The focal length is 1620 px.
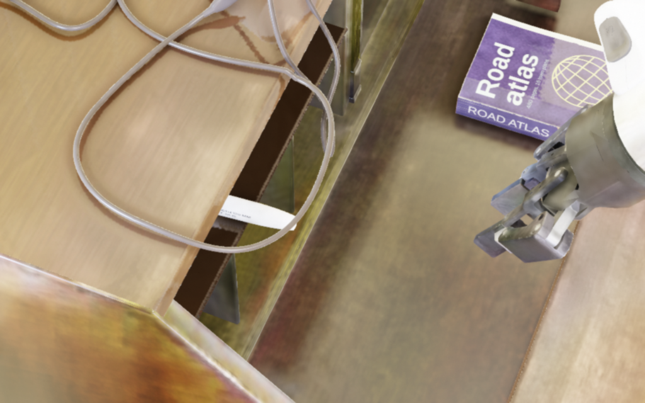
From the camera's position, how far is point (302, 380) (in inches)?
54.32

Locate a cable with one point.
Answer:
(222, 6)

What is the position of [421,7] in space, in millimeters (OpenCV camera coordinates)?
(98, -192, 1602)

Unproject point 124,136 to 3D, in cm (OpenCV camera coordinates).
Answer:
(-14.7, -4.9, 120.6)

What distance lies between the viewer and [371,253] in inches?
57.03

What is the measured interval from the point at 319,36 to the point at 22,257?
0.38 metres

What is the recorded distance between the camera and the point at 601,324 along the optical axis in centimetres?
141.3

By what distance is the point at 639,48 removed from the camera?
1.05 m

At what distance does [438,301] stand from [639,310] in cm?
17.7

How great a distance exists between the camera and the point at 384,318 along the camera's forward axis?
1413 mm

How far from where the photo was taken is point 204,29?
49.65 inches

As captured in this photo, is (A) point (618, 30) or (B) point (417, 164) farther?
(B) point (417, 164)

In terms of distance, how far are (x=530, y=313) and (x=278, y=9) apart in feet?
1.18

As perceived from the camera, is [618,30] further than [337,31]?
No

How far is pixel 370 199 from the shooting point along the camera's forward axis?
147.9 centimetres

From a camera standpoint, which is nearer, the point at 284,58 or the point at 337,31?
the point at 284,58

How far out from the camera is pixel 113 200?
117.5 cm

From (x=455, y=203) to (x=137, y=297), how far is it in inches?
17.03
